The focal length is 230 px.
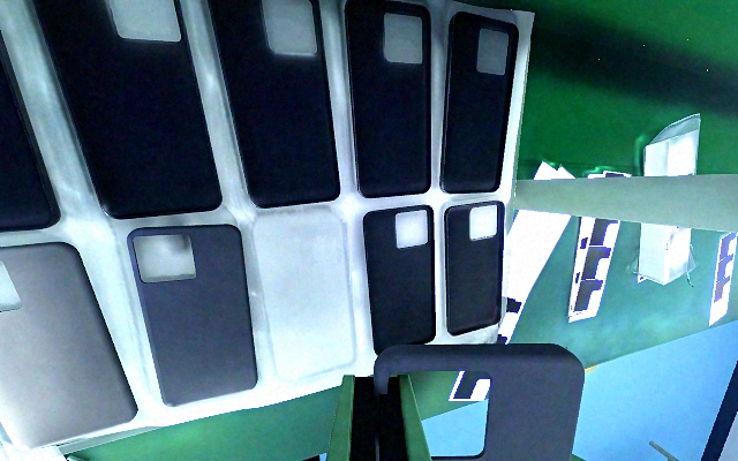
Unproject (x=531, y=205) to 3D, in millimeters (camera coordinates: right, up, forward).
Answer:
(216, 33, 307)

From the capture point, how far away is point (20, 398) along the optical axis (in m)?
0.18

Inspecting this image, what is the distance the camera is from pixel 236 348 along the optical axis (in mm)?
215

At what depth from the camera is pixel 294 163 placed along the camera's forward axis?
8.26 inches

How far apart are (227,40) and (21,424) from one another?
0.34m

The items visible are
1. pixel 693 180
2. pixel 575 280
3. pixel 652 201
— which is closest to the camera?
pixel 693 180

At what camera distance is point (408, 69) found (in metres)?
0.22

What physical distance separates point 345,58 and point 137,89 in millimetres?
163

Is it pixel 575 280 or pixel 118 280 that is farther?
pixel 575 280

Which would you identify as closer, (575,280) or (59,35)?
(59,35)

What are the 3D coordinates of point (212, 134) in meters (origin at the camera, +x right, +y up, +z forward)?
(-0.129, 0.079, 0.189)

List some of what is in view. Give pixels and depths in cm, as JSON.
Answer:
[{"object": "phone cases", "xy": [80, 362], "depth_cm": 18.5}, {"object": "white tray", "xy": [332, 297], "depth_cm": 24.1}, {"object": "off-white post", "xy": [594, 199], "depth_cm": 24.2}, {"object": "black phone case", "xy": [155, 112], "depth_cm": 17.5}]

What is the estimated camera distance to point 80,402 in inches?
7.53

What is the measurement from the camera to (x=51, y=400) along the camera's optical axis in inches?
7.29

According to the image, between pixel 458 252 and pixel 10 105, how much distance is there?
38.7cm

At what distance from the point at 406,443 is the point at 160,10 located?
0.963 ft

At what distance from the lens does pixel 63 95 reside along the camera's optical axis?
15.5 cm

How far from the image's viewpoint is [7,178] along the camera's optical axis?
0.16 meters
